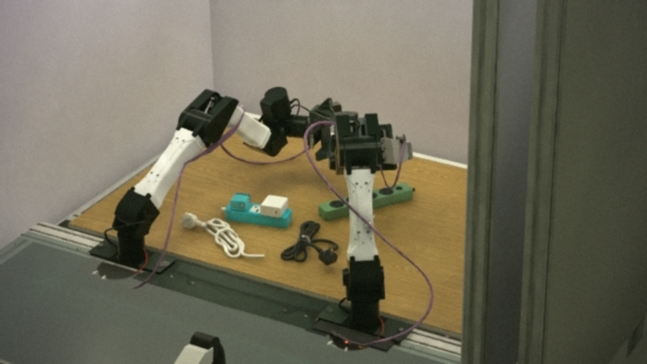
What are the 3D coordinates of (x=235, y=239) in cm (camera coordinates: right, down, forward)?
(-20.5, 13.4, 397.5)

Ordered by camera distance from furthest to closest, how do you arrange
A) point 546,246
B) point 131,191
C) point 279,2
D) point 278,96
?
1. point 279,2
2. point 278,96
3. point 131,191
4. point 546,246

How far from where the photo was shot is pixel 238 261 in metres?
3.930

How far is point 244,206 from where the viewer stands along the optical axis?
13.352 ft

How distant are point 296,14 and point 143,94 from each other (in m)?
0.446

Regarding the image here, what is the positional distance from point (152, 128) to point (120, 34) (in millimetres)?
323

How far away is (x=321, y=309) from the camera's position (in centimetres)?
374.5

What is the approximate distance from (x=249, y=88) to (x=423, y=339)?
1.211 meters

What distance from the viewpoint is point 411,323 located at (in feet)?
12.156

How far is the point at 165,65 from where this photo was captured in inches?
174.71

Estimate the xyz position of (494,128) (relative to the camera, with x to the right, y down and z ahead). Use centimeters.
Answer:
(30.3, -9.5, 302.4)

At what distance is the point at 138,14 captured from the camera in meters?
4.280

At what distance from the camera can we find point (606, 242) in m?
3.457

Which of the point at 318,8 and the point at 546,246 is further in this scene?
the point at 318,8

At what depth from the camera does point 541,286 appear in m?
3.032

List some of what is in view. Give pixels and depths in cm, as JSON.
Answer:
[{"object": "white square charger plug", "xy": [273, 206], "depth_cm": 404.4}, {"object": "blue power strip", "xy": [232, 215], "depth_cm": 409.2}]

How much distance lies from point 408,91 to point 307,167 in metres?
0.322

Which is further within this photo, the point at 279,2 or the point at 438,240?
the point at 279,2
